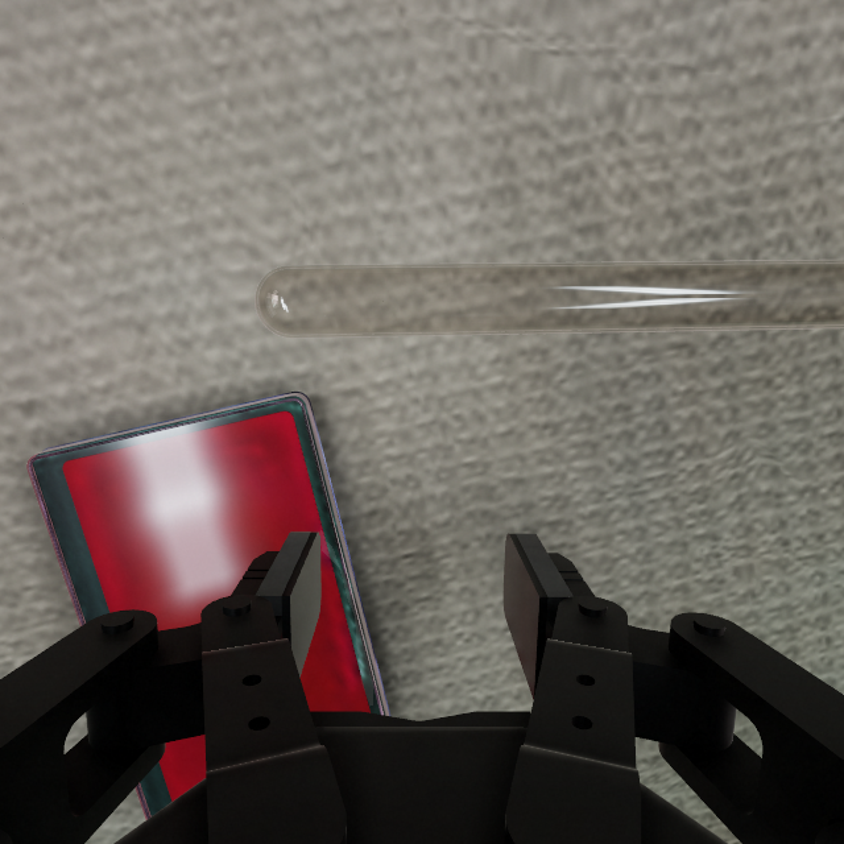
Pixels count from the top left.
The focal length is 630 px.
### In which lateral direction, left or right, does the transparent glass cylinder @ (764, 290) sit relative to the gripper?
Right.

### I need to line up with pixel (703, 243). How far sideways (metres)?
Right by 0.088 m.

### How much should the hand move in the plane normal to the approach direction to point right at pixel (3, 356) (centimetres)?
Left by 11.7 cm / up by 5.0 cm.

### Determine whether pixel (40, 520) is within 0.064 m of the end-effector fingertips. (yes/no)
No.

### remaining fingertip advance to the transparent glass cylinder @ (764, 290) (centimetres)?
3.0 cm.

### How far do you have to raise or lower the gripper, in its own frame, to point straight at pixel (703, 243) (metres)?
Up by 0.083 m.

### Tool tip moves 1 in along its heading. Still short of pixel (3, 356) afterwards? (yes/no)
Yes.

